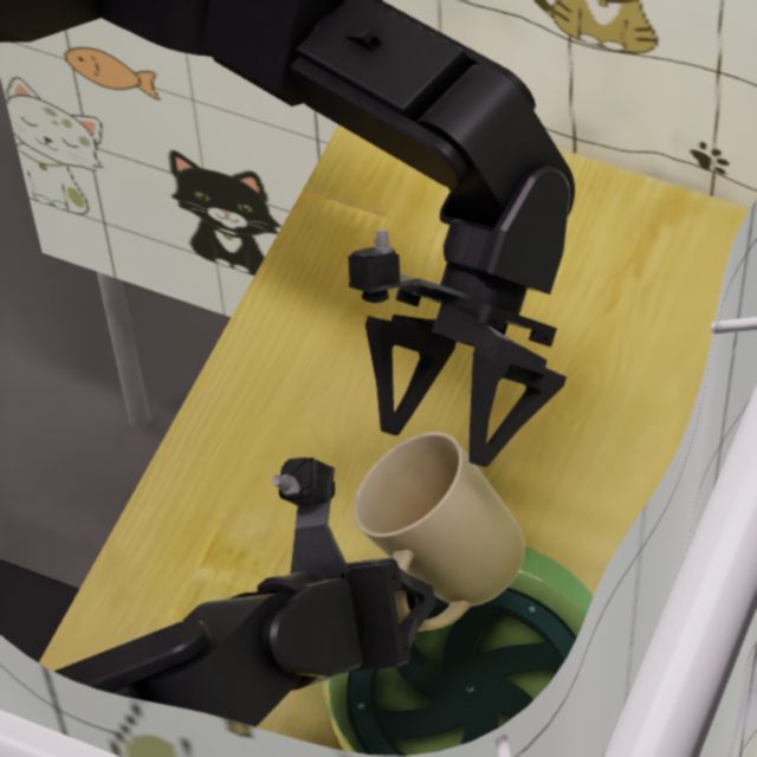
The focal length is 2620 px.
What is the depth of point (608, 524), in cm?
193.4
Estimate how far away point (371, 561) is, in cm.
168.3
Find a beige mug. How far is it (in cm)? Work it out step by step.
Position in the image: (411, 509)
Edge pixels: (392, 447), (482, 603)
Apparent span = sqrt((482 - 392)**2 + (603 - 447)**2) = 180 px
Real span ~ 12.2 cm
Distance = focal length * real span / apparent span = 2620 * 12.2 / 180 = 177.6 cm
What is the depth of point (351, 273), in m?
1.70
